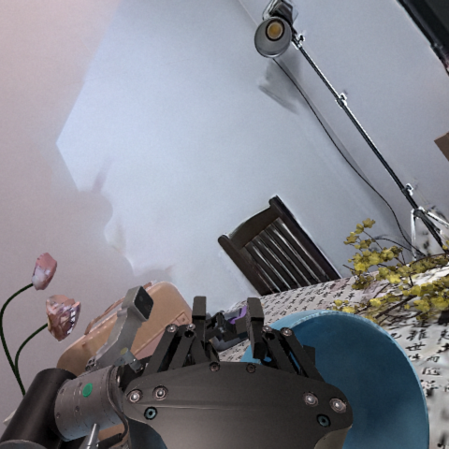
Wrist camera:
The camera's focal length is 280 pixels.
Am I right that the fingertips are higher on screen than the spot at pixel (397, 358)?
yes
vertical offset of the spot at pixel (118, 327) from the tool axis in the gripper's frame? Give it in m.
down by 0.153
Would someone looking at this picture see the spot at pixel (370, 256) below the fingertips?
no
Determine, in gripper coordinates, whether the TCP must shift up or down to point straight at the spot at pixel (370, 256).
down
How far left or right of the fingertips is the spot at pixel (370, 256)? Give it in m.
right by 0.236
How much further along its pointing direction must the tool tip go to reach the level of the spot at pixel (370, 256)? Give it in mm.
246
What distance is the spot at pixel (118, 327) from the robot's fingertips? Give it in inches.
9.8
